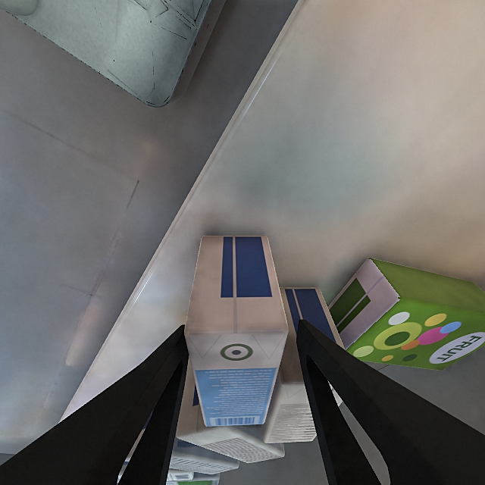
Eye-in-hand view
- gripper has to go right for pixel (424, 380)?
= Yes
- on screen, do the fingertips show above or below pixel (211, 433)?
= Above
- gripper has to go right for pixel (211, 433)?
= No
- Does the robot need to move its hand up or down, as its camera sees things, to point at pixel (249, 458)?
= down
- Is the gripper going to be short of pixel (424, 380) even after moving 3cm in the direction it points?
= Yes
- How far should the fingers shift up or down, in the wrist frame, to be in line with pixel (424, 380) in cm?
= 11.8 down
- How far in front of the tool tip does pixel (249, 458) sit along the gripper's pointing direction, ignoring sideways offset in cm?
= 2.5
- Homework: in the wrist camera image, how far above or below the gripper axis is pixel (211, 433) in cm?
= 9.4 down
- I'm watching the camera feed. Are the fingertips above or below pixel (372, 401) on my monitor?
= Above
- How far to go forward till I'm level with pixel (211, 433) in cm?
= 0.7
